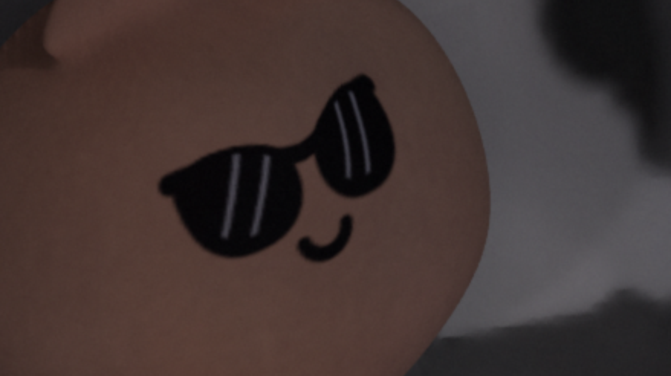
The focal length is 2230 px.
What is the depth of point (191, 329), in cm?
32.9
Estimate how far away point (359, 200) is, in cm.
33.6
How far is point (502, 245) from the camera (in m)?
0.427
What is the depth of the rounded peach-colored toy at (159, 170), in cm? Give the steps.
True size: about 8.1 cm
Opposite edges: (3, 45), (407, 369)
Size in the image = sqrt((407 - 3)^2 + (369 - 45)^2) = 518 px
Distance from the camera = focal length * true size / size in the image = 2230 * 8.1 / 518 = 34.9 cm
